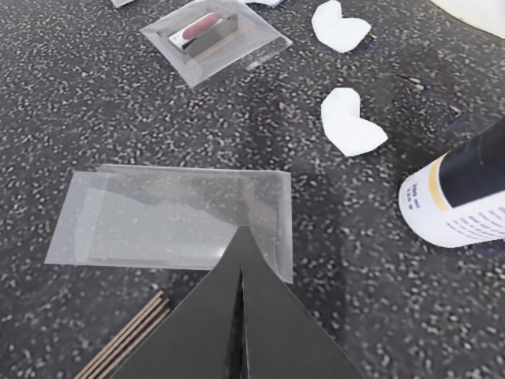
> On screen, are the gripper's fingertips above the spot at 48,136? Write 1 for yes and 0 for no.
0.
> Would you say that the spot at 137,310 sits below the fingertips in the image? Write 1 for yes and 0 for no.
1.
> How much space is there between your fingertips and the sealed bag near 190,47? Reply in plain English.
Approximately 16.4 cm.
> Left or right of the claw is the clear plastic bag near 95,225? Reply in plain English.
Left.
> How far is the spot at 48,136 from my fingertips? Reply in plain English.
It measures 17.5 cm.
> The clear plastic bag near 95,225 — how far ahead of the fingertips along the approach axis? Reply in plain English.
Around 2.0 cm to go.
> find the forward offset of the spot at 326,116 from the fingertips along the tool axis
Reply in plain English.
Approx. 10.3 cm.
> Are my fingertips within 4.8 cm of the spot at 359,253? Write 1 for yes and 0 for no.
0
